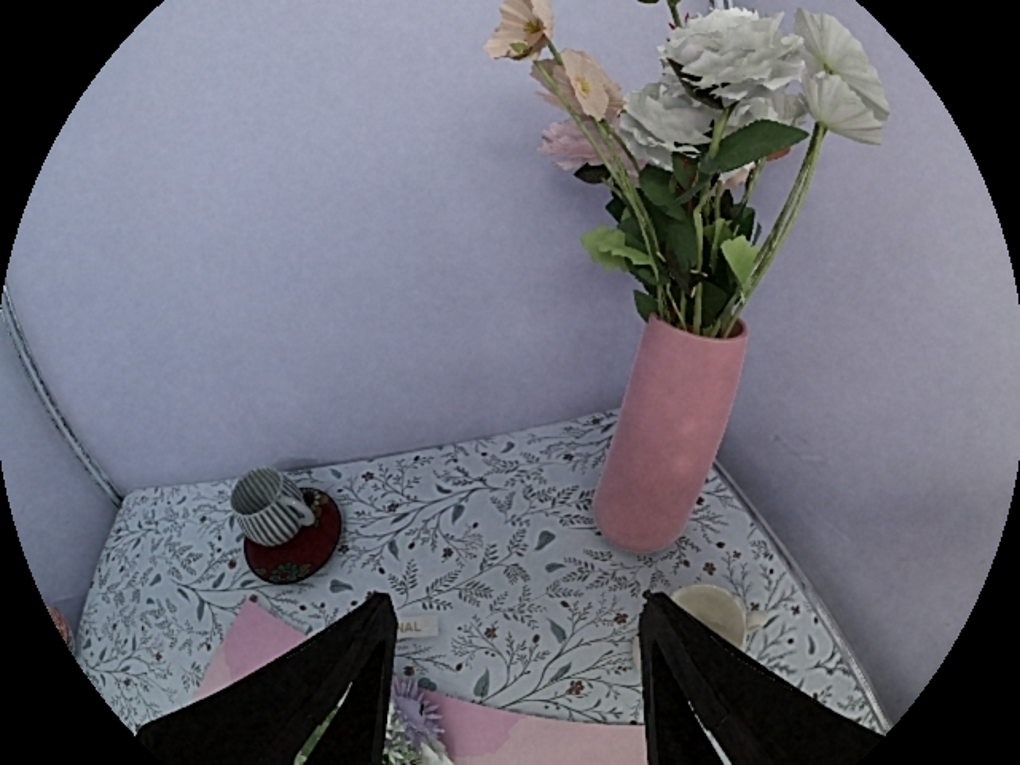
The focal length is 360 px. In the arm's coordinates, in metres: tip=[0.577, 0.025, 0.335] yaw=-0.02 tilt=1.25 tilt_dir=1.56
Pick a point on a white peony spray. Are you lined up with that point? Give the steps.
White peony spray: pixel (708, 82)
Where the gripper would land, going straight down: (525, 693)
Error right in the picture ~ 0.087 m
Error up in the picture ~ 0.129 m
Picture right, in the arm's axes = (cos(yaw), sin(yaw)) = (cos(-0.02), sin(-0.02)) = (1.000, -0.020)
Picture up, in the arm's axes = (-sin(yaw), cos(yaw)) = (0.020, 1.000)
Move = error right * picture right + error up * picture up = 0.087 * (1.000, -0.020) + 0.129 * (0.020, 1.000) = (0.090, 0.127) m
Target = tip + move = (0.577, 0.025) + (0.090, 0.127) = (0.667, 0.152) m
Length of the move = sqrt(0.090**2 + 0.127**2) = 0.156 m
Lined up (within 0.02 m)? 0.156 >= 0.02, so no
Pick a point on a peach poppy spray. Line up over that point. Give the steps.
Peach poppy spray: pixel (569, 74)
Where the gripper would land, going straight down: (525, 693)
Error right in the picture ~ 0.033 m
Error up in the picture ~ 0.193 m
Picture right, in the arm's axes = (cos(yaw), sin(yaw)) = (cos(-0.02), sin(-0.02)) = (1.000, -0.020)
Picture up, in the arm's axes = (-sin(yaw), cos(yaw)) = (0.020, 1.000)
Move = error right * picture right + error up * picture up = 0.033 * (1.000, -0.020) + 0.193 * (0.020, 1.000) = (0.037, 0.192) m
Target = tip + move = (0.577, 0.025) + (0.037, 0.192) = (0.614, 0.217) m
Length of the move = sqrt(0.037**2 + 0.192**2) = 0.196 m
Lined up to begin with (within 0.02 m)? 0.196 >= 0.02, so no
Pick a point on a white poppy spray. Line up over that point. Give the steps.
White poppy spray: pixel (746, 255)
Where the gripper would land, going straight down: (525, 693)
Error right in the picture ~ 0.148 m
Error up in the picture ~ 0.172 m
Picture right, in the arm's axes = (cos(yaw), sin(yaw)) = (cos(-0.02), sin(-0.02)) = (1.000, -0.020)
Picture up, in the arm's axes = (-sin(yaw), cos(yaw)) = (0.020, 1.000)
Move = error right * picture right + error up * picture up = 0.148 * (1.000, -0.020) + 0.172 * (0.020, 1.000) = (0.151, 0.169) m
Target = tip + move = (0.577, 0.025) + (0.151, 0.169) = (0.728, 0.194) m
Length of the move = sqrt(0.151**2 + 0.169**2) = 0.227 m
Lined up to begin with (within 0.02 m)? 0.227 >= 0.02, so no
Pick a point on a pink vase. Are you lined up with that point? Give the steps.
Pink vase: pixel (689, 432)
Where the gripper would land, going straight down: (525, 693)
Error right in the picture ~ 0.137 m
Error up in the picture ~ 0.167 m
Picture right, in the arm's axes = (cos(yaw), sin(yaw)) = (cos(-0.02), sin(-0.02)) = (1.000, -0.020)
Picture up, in the arm's axes = (-sin(yaw), cos(yaw)) = (0.020, 1.000)
Move = error right * picture right + error up * picture up = 0.137 * (1.000, -0.020) + 0.167 * (0.020, 1.000) = (0.140, 0.164) m
Target = tip + move = (0.577, 0.025) + (0.140, 0.164) = (0.717, 0.189) m
Length of the move = sqrt(0.140**2 + 0.164**2) = 0.216 m
Lined up (within 0.02 m)? 0.216 >= 0.02, so no
